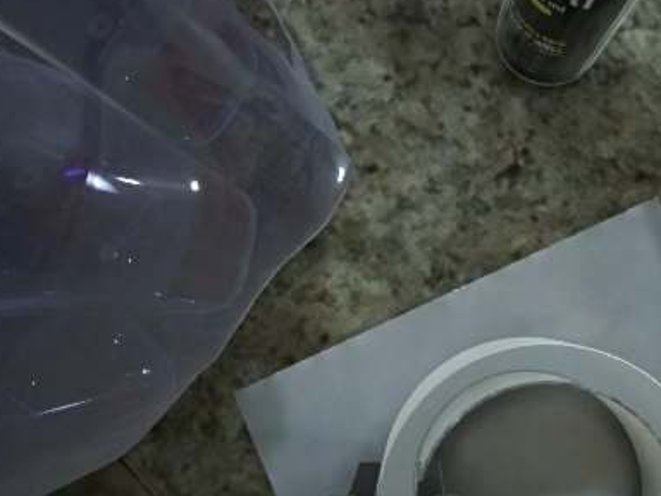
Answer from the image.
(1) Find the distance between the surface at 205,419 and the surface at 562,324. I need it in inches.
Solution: approx 6.6in
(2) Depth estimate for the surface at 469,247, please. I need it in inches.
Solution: Estimated at 9.4in.
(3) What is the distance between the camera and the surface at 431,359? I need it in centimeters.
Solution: Roughly 17.3cm.
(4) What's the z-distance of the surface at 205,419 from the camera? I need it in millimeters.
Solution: The depth is 251mm.
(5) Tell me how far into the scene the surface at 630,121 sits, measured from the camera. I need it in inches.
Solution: I'd say 9.1in.
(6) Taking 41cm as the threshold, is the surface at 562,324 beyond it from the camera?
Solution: No
